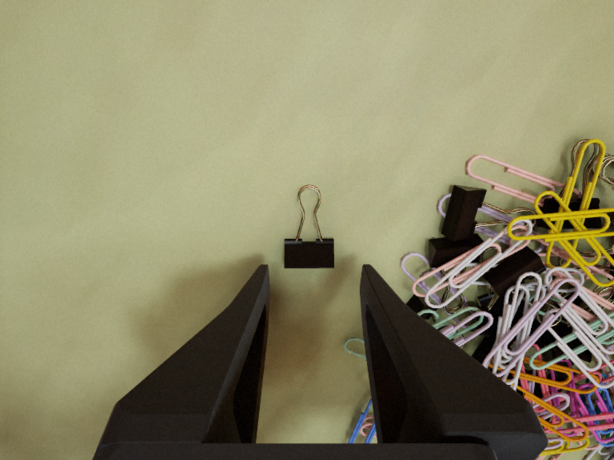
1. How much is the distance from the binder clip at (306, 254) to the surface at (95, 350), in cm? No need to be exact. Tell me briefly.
The binder clip at (306, 254) and the surface at (95, 350) sit about 11 centimeters from each other.
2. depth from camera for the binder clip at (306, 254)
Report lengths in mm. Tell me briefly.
From where the picture was taken, the binder clip at (306, 254) is about 150 millimeters away.
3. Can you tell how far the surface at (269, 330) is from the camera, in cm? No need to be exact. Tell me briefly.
The surface at (269, 330) lies at roughly 17 centimeters from the camera.
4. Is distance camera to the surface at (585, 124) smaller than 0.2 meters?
yes
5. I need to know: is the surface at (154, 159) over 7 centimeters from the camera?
yes
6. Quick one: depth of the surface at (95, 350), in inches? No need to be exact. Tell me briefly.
The surface at (95, 350) has a depth from the camera of 7 inches.
